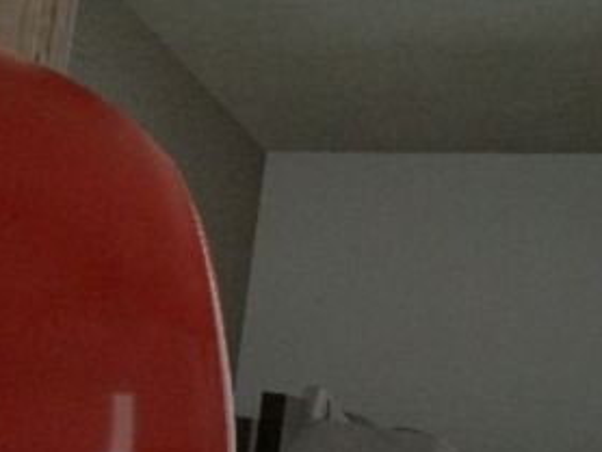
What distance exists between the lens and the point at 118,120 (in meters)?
0.164

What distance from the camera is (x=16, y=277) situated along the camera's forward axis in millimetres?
124

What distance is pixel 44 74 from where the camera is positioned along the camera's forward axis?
162 mm

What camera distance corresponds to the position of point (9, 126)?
0.139 m

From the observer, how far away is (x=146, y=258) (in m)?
0.141

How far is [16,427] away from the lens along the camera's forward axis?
0.118m
